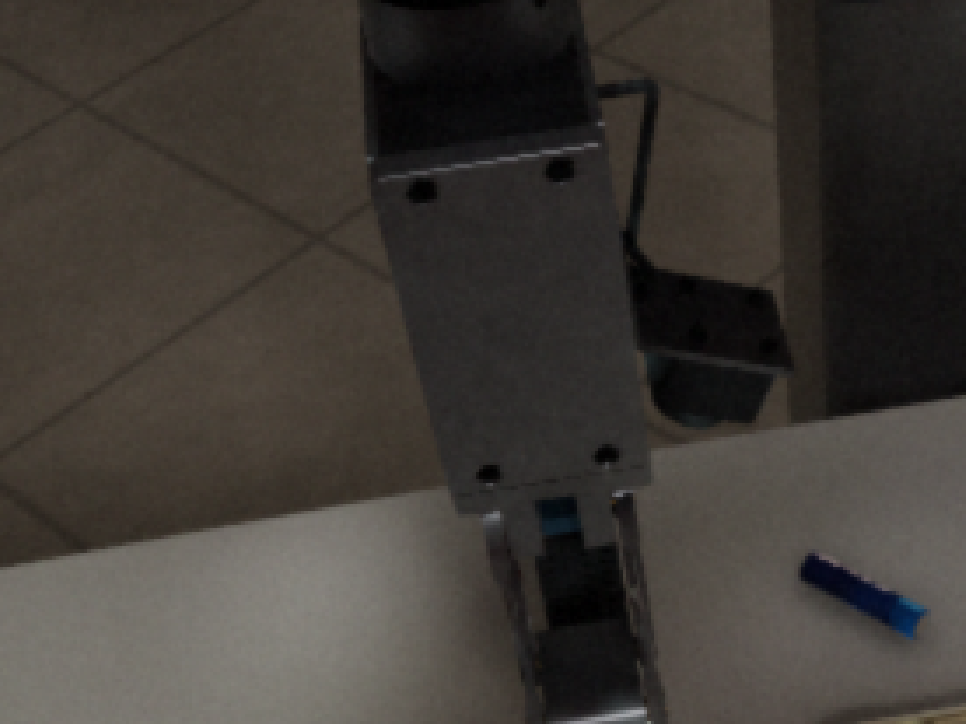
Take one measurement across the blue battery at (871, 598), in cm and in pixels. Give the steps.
True span ≈ 4.4 cm
Opposite edges: (803, 563), (927, 627)
Apparent span = sqrt((927 - 803)^2 + (627 - 563)^2) = 140 px
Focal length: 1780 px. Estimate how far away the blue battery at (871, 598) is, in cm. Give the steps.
Distance from the camera = focal length * true span / apparent span = 1780 * 4.4 / 140 = 55.9 cm
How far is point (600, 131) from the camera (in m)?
0.297
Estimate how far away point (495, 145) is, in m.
0.296
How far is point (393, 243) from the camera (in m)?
0.303
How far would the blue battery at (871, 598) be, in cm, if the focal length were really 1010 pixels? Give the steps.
Distance from the camera = focal length * true span / apparent span = 1010 * 4.4 / 140 = 31.7 cm
